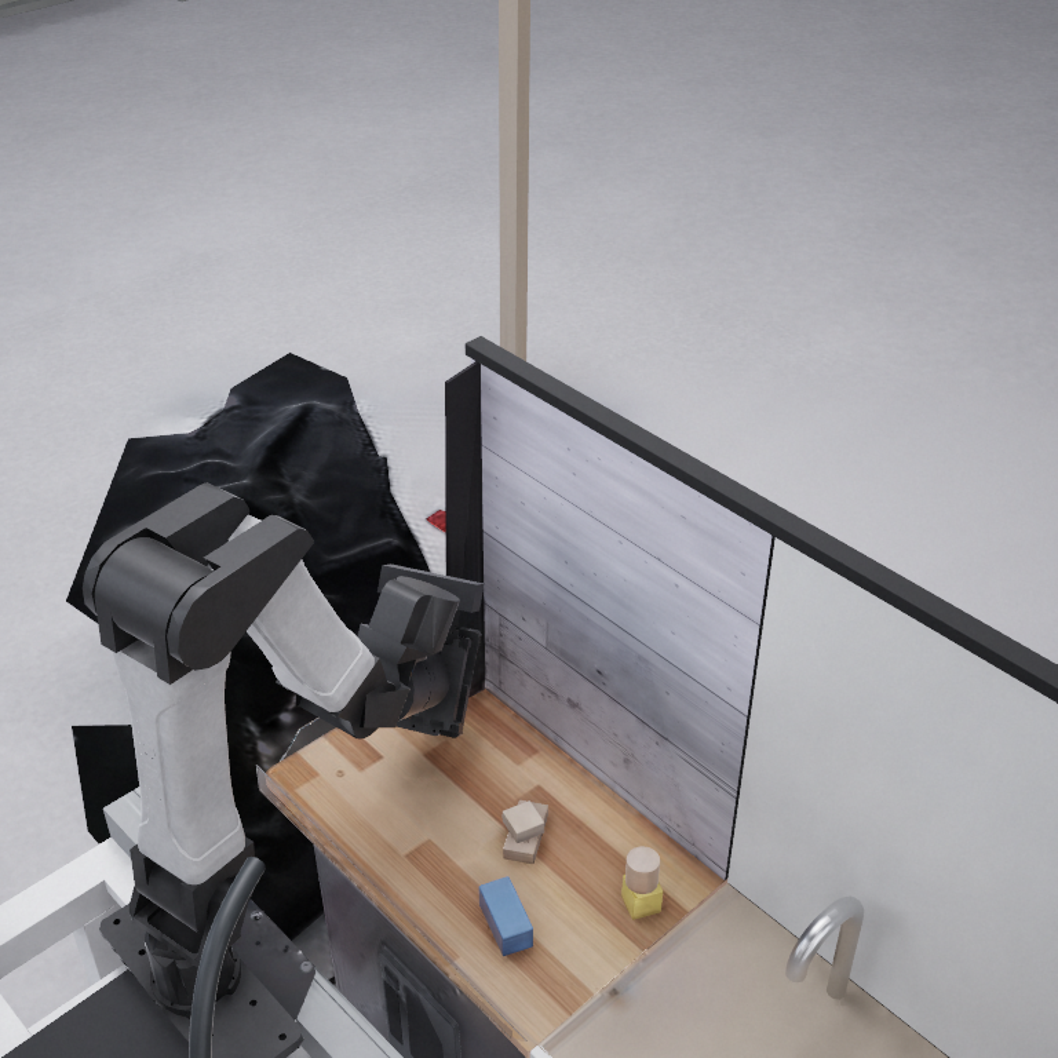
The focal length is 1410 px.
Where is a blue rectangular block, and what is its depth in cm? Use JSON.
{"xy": [514, 937], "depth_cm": 117.5}
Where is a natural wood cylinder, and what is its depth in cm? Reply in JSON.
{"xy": [644, 875], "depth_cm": 118.6}
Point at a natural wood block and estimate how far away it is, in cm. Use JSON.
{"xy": [532, 825], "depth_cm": 126.1}
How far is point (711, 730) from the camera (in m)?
1.17
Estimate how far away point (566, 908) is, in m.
1.23
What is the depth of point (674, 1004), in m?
1.15
